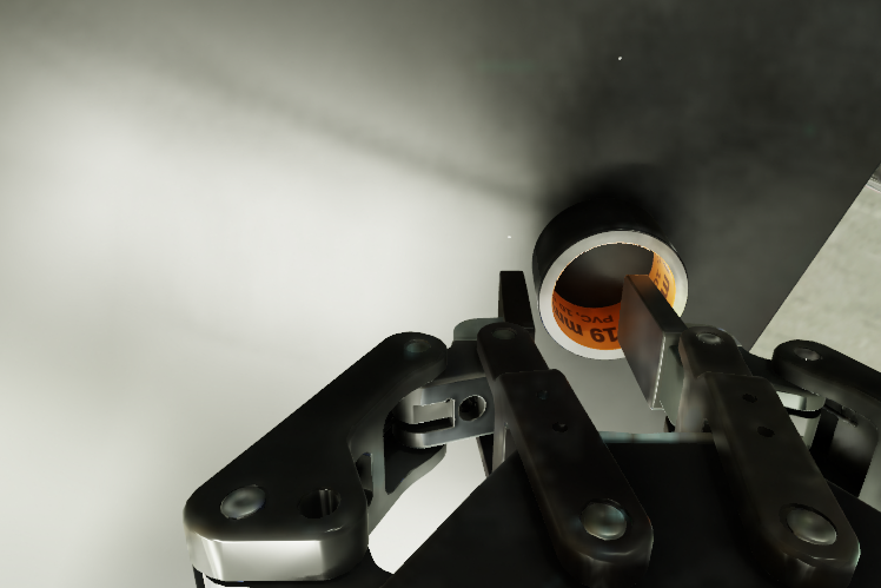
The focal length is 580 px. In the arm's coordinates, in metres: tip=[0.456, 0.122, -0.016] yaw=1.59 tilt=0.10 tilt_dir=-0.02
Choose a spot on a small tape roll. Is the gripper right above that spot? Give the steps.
Small tape roll: at (587, 231)
Where the gripper would land: (556, 254)
Error right in the picture ≈ 0.003 m
Error up in the picture ≈ 0.019 m
Picture right, in the arm's axes = (cos(yaw), sin(yaw)) = (cos(1.59), sin(1.59)) = (-0.019, 1.000)
Picture up, in the arm's axes = (-sin(yaw), cos(yaw)) = (-1.000, -0.019)
Move = error right × picture right + error up × picture up = 0.003 × (-0.019, 1.000) + 0.019 × (-1.000, -0.019) = (-0.019, 0.003) m
Goal = tip + move = (0.456, 0.122) + (-0.019, 0.003) = (0.437, 0.125) m
Distance to move = √((-0.019)² + 0.003²) = 0.019 m
Lined up (within 0.02 m)? 0.019 < 0.02, so yes
